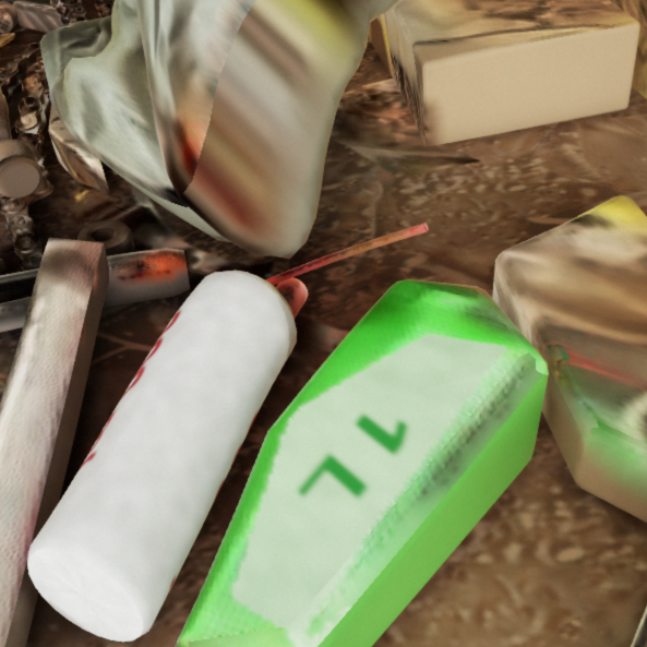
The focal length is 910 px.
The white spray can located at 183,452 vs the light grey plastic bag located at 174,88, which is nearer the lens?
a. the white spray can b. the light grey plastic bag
a
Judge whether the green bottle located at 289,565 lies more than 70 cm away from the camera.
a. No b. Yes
a
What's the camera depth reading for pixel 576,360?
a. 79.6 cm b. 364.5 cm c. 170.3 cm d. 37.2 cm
d
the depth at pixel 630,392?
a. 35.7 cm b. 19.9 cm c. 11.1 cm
a
